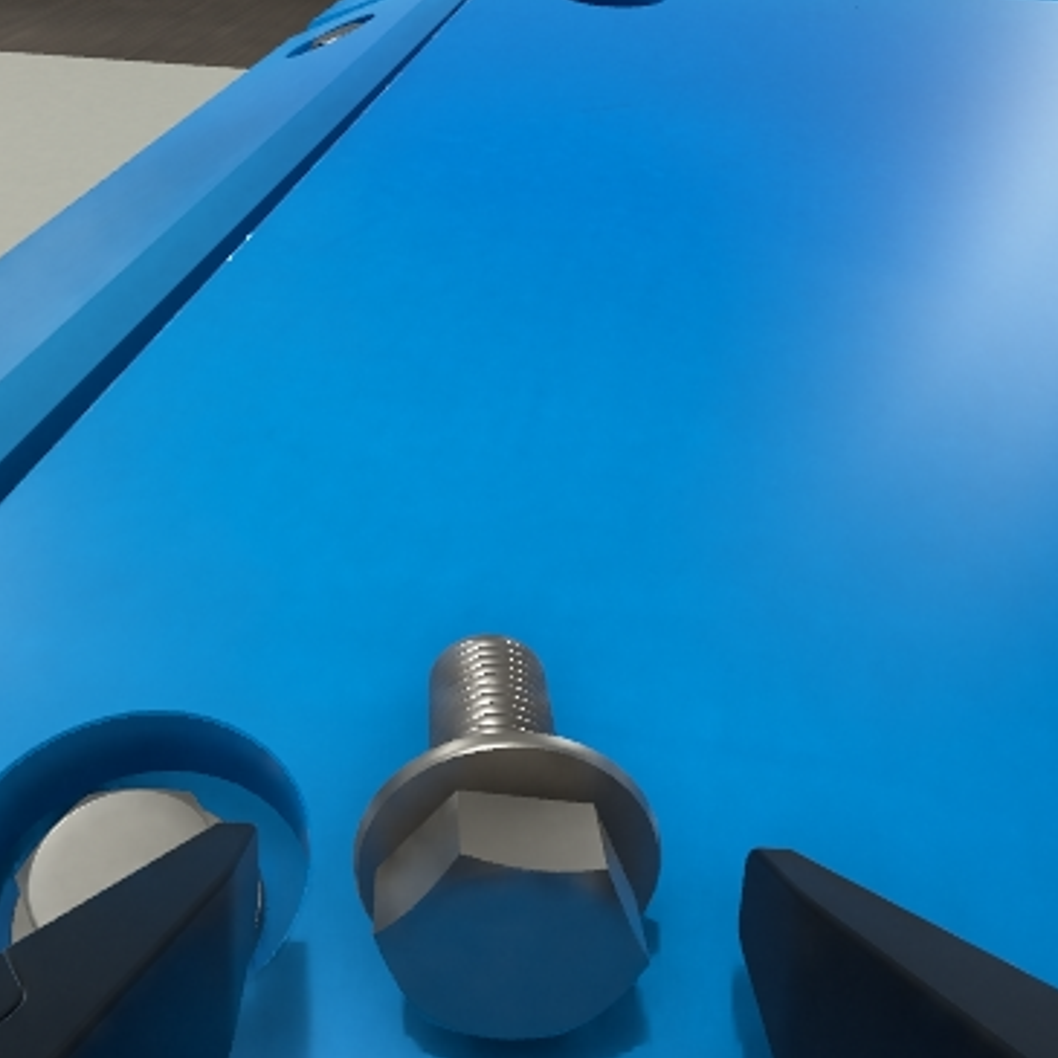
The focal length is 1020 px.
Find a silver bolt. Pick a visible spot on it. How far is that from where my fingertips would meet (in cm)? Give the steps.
Where the fingertips would meet: pixel (497, 884), depth ≈ 10.6 cm
Silver bolt: pixel (526, 911), depth ≈ 9.6 cm
Ahead = object depth − fingertip depth = 9.6 − 10.6 = -1.0 cm
Right of the fingertips ≈ 0.2 cm
Down from the fingertips ≈ -0.1 cm
Straight-line distance = √(ahead² + right² + down²) = √((-1.0)² + 0.2² + (-0.1)²) = 1.0 cm
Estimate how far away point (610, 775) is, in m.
0.104
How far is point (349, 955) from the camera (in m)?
0.118
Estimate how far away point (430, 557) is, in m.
0.169
